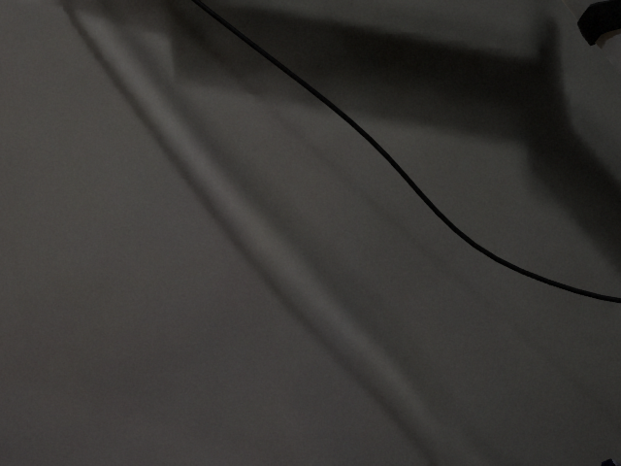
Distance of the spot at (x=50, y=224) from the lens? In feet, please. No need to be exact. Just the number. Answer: 5
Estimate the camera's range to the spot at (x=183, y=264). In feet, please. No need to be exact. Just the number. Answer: 5
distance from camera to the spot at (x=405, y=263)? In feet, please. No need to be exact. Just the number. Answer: 5
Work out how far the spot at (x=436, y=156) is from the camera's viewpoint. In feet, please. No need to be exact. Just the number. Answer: 5
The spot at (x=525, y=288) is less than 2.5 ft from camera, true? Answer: No.
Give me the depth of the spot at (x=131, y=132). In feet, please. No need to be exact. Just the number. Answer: 5
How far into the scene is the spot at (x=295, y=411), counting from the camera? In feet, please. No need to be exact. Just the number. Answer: 5
